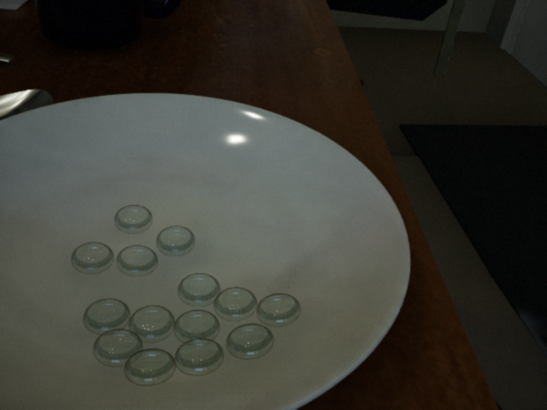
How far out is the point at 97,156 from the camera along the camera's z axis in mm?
306

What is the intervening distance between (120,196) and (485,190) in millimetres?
1653

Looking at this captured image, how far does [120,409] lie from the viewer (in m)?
0.183

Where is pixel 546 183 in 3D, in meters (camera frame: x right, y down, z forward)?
(0.864, -0.069, 1.838)

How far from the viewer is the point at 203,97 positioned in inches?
13.19

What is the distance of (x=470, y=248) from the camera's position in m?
1.558

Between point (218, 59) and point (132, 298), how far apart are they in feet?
0.881

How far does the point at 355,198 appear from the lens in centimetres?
28.2

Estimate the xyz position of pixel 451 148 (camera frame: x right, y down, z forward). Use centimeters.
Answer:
(60.0, -19.1, 195.5)

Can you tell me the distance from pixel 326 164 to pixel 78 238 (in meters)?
0.127

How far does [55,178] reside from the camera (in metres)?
0.289

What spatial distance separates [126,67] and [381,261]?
0.892 feet

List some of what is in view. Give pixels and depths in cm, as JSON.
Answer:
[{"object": "glass pebble", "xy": [233, 304], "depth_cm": 22.8}]

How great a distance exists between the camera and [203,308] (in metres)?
0.236

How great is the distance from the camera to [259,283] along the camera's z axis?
250mm

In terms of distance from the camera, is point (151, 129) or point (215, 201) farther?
point (151, 129)

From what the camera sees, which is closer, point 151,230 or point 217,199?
point 151,230

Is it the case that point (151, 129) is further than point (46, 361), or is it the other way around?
point (151, 129)
